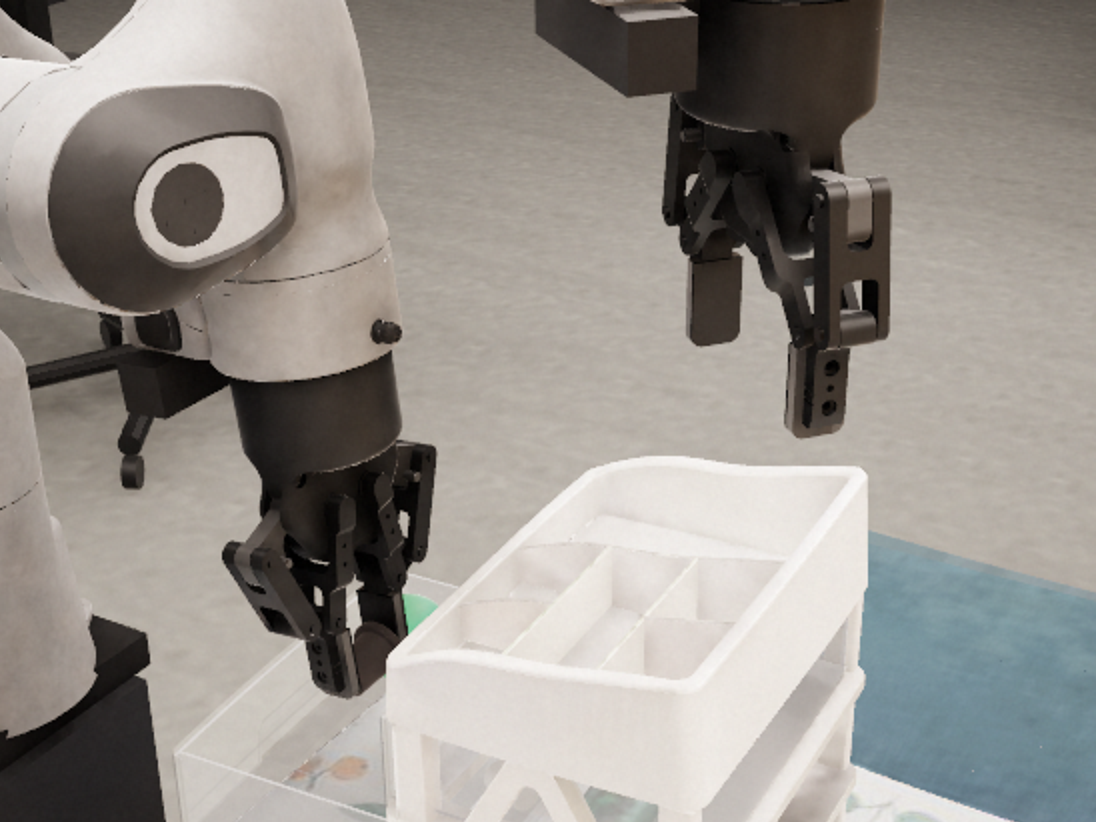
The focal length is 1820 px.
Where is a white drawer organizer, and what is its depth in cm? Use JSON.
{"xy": [673, 631], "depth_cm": 79.4}
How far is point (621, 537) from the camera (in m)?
0.94
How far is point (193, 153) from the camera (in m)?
0.69
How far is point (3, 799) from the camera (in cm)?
107.3
